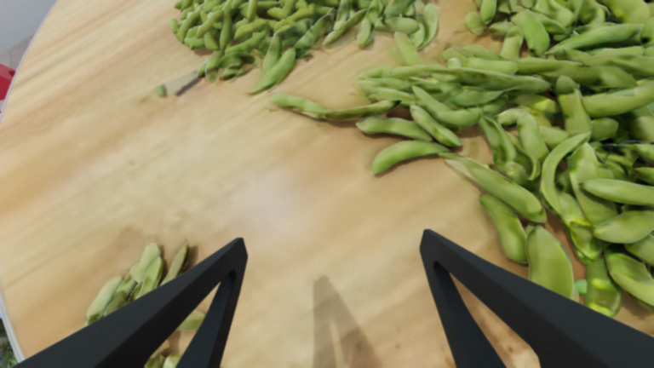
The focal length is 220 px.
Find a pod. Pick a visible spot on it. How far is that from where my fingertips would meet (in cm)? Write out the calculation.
Where the fingertips would meet: pixel (332, 243), depth ≈ 11.2 cm
Pod: pixel (413, 146), depth ≈ 16.7 cm
Ahead = object depth − fingertip depth = 16.7 − 11.2 = 5.5 cm
Right of the fingertips ≈ 6.2 cm
Down from the fingertips ≈ -5.8 cm
Straight-line distance = √(ahead² + right² + down²) = √(5.5² + 6.2² + (-5.8)²) = 10.1 cm
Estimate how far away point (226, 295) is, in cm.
9.6
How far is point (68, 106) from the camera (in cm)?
27.9
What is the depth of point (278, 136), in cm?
20.4
